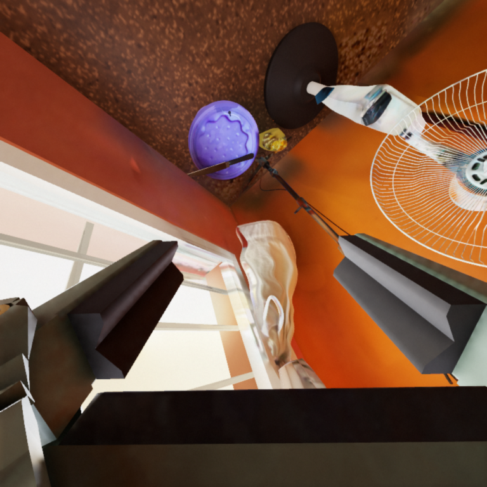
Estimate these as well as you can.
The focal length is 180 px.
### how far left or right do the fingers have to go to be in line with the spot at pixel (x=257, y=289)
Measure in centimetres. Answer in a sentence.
Measured sideways from the fingers, the position of the spot at pixel (x=257, y=289) is 2.7 centimetres right.

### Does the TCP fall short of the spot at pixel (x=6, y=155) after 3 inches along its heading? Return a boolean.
True

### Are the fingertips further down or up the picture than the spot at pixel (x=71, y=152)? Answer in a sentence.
The fingertips are further down in the picture.

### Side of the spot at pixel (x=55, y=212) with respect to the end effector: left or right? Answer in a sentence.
For alignment with the spot at pixel (x=55, y=212), the direction of travel is left.

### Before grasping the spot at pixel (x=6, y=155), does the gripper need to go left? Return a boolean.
True

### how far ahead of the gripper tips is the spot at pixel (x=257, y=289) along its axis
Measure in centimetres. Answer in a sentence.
Ignoring sideways offset, the spot at pixel (x=257, y=289) is ahead of the fingertips along the gripper's pointing direction by 32.6 centimetres.

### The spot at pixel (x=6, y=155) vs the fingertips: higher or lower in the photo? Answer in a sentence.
In the photo, the spot at pixel (x=6, y=155) appears higher than the fingertips.

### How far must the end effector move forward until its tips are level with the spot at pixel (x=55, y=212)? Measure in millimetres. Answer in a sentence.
Along the tool axis, the spot at pixel (x=55, y=212) sits beyond the tool tip by 241 millimetres.

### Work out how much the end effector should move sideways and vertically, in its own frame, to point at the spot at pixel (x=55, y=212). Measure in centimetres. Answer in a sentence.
Aligning the claw with the spot at pixel (x=55, y=212) in the tool frame takes 36.1 centimetres left and 2.4 centimetres down.

